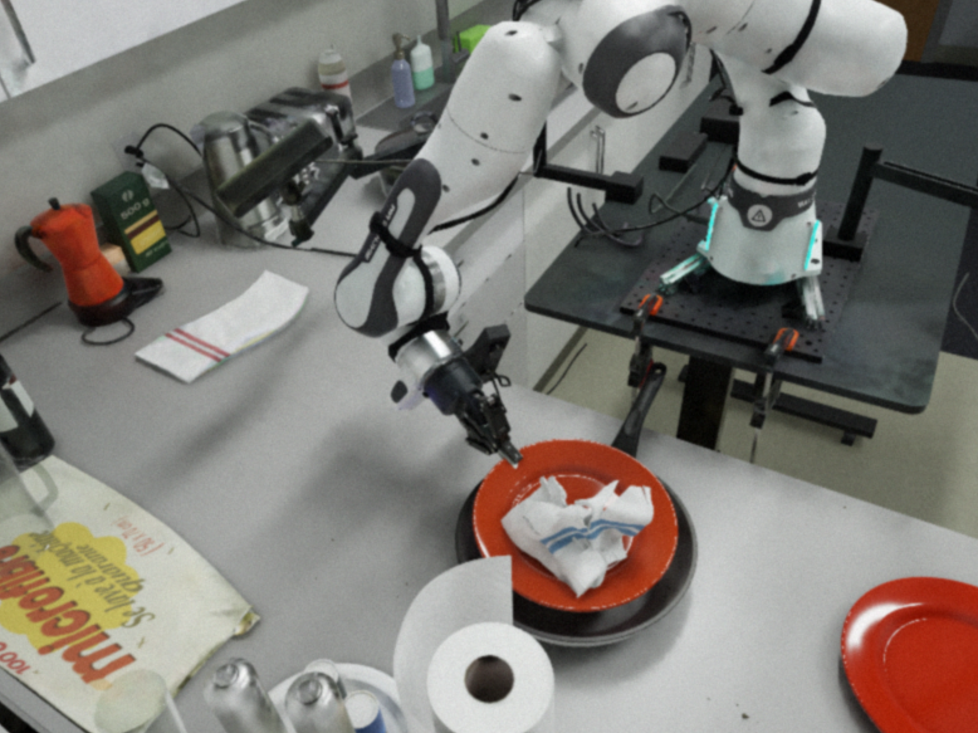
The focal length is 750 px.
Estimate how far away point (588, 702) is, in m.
0.878
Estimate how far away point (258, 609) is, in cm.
100.4
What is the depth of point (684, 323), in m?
1.145
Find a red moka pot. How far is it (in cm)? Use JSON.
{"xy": [65, 234], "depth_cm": 138.8}
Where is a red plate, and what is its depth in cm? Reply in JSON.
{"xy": [962, 677], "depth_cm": 85.6}
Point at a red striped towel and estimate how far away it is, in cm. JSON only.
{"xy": [274, 313], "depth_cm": 148.8}
